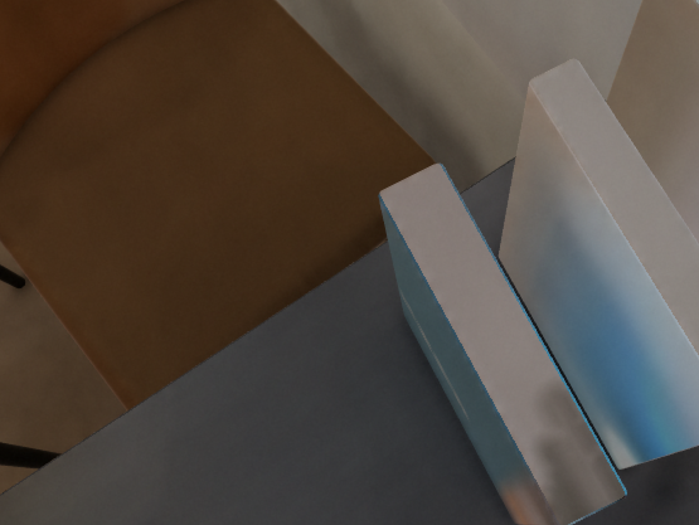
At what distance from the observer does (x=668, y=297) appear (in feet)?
1.031

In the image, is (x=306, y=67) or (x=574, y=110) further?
(x=306, y=67)

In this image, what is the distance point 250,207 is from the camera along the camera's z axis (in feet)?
2.914

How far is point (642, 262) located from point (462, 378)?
0.101 meters

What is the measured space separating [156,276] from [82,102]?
21.9 centimetres

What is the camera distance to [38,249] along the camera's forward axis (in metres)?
0.904

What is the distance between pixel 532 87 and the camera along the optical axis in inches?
13.50

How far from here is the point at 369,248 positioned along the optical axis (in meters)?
0.886

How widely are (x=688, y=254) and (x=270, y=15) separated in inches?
28.07

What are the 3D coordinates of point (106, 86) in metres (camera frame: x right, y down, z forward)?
(-0.262, -0.190, 0.948)

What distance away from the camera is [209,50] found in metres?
0.944

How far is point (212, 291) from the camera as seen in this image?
0.868 metres

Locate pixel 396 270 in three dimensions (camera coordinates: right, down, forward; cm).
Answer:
(2.4, 0.4, 44.7)

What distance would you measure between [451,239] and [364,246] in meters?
0.534

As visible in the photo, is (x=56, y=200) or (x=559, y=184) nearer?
(x=559, y=184)

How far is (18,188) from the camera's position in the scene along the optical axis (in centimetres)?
92.6

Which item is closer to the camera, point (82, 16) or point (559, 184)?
point (559, 184)
